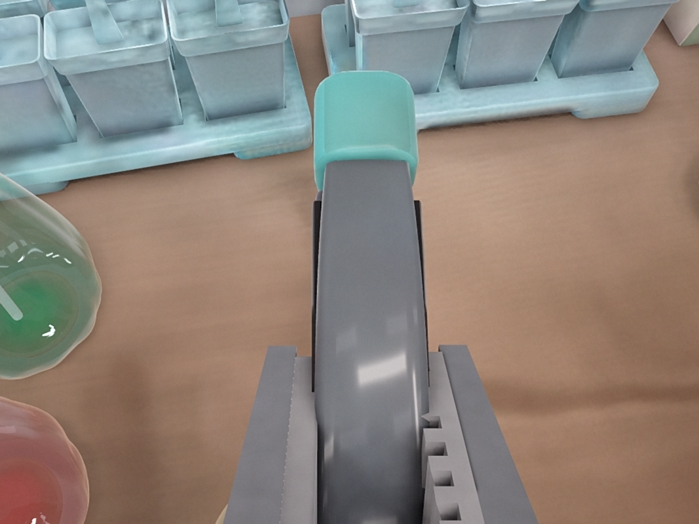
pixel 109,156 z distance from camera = 37.0 centimetres
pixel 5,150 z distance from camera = 36.8 centimetres
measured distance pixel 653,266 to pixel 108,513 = 31.3 centimetres
